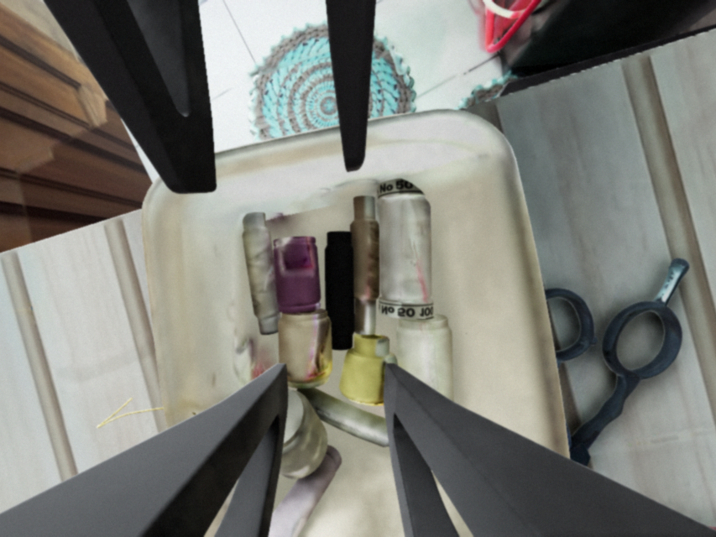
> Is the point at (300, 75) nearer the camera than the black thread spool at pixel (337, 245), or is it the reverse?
the black thread spool at pixel (337, 245)
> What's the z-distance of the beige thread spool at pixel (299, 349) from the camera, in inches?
~4.3 in
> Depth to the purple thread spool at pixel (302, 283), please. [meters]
~0.113 m
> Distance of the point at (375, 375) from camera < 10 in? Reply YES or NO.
YES
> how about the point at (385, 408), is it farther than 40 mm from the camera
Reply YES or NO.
YES
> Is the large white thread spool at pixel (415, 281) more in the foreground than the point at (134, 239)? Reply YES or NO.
YES
